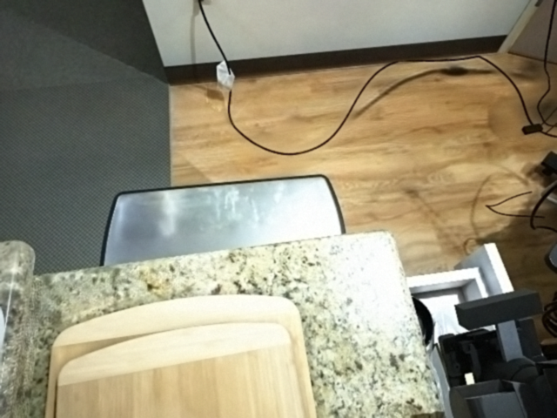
Which is closer: the surface at x=224, y=205, the surface at x=113, y=124? The surface at x=224, y=205.
Which is nearer to the camera, would you say: the surface at x=353, y=412 or the surface at x=346, y=121? The surface at x=353, y=412.
How far does the camera sit from the surface at x=273, y=75 in cm? ~184 cm.
From the camera, how far is the surface at x=154, y=97 in cm? ~178 cm.
Give me the depth of the surface at x=140, y=224. Answer in cm. ~81 cm.
Now find how far the surface at x=346, y=121 is from the surface at x=113, y=124. Answer in cm. ~101 cm.
How far is the surface at x=224, y=205 located from the surface at x=353, y=412 in cm? ~48 cm.
distance the surface at x=273, y=75 and the surface at x=154, y=97
Answer in cm. ~55 cm.
